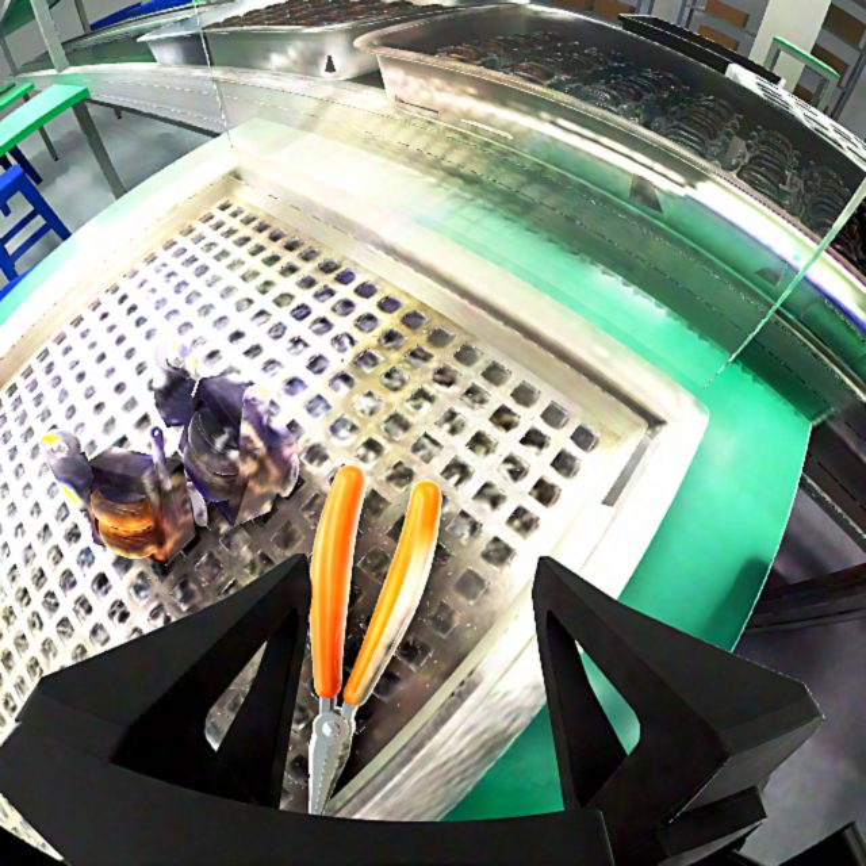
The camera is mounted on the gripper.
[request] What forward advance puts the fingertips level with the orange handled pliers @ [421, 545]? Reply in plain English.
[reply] Something like 3.7 cm.
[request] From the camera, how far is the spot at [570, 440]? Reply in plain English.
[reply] It's about 19.8 cm away.
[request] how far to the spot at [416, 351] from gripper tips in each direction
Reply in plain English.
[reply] That's 0.4 cm to the left, 2.9 cm up and 13.4 cm forward.
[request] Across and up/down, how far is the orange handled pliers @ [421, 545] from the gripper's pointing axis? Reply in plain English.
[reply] To line the gripper up with the orange handled pliers @ [421, 545] in its own frame, it should move 0.1 cm to the left and 1.9 cm down.
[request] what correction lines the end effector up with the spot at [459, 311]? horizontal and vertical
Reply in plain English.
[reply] 1.9 cm to the right and 4.8 cm up, then it's aligned.
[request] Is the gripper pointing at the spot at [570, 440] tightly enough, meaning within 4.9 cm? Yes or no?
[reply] No
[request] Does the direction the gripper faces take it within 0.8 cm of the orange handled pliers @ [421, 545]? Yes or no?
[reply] No
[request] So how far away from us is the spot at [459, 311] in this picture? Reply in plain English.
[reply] The depth is 22.3 cm.
